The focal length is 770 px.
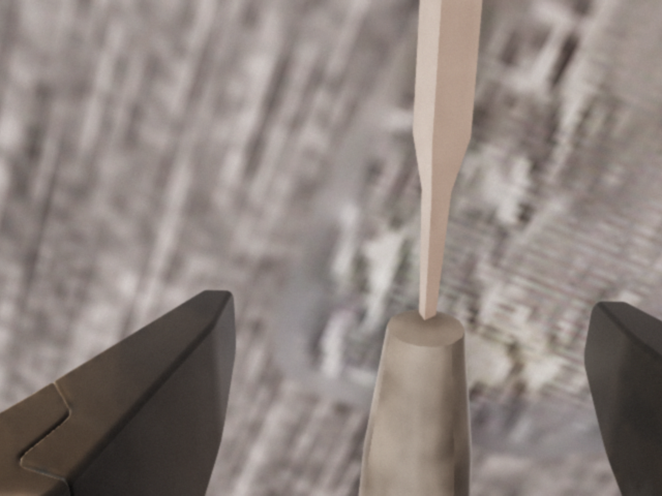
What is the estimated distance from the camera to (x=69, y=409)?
72 millimetres

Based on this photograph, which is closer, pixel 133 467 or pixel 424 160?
pixel 133 467

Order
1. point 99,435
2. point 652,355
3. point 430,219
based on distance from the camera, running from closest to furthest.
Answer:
point 99,435 → point 652,355 → point 430,219

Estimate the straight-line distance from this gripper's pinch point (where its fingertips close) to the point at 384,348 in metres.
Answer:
0.010

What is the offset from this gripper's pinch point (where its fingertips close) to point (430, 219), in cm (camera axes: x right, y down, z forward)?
(0.3, -1.6, -0.2)

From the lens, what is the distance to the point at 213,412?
0.097 m

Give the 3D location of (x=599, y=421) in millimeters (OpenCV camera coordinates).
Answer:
(36, 23, 103)

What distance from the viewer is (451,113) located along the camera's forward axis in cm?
10.3

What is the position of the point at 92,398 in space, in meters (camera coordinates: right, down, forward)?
(-0.023, 0.014, 0.074)

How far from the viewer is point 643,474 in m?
0.090

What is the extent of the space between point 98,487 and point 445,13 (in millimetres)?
68

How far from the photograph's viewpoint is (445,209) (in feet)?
0.364

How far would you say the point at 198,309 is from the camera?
9.9 centimetres

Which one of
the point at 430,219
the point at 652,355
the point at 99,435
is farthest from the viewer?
the point at 430,219

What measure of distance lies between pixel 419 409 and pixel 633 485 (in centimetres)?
3.3

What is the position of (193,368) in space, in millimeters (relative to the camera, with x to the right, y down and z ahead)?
(-16, 14, 88)

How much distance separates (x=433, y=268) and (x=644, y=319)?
3.0cm

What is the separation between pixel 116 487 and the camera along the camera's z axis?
0.226 feet

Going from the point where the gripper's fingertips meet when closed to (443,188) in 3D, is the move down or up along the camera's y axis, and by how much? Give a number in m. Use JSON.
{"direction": "up", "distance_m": 0.020}

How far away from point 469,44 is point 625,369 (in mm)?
46

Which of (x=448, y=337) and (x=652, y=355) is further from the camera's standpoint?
(x=448, y=337)

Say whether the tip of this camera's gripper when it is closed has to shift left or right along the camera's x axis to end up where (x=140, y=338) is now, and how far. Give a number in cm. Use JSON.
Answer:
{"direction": "left", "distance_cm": 3.4}

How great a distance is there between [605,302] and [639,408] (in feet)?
0.060

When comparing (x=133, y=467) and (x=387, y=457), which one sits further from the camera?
(x=387, y=457)

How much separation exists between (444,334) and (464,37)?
0.142 ft

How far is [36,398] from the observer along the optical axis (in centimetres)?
7.3

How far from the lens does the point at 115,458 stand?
6.8 centimetres
